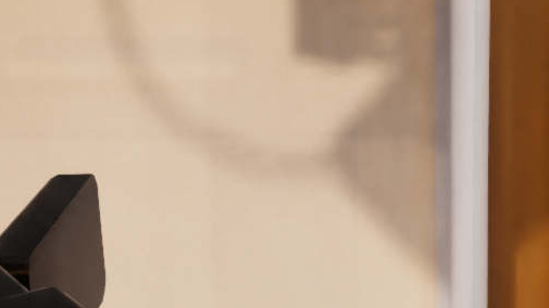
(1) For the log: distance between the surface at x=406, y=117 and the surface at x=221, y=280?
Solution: Just about 109 millimetres.
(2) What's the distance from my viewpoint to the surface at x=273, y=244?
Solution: Somewhere near 448 millimetres.
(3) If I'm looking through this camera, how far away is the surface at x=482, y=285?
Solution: About 274 millimetres from the camera.
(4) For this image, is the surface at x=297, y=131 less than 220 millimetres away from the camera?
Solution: no
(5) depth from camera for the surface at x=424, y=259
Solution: The camera is 435 millimetres from the surface at x=424, y=259.
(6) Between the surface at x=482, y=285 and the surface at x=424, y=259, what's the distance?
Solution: Somewhere around 161 millimetres.
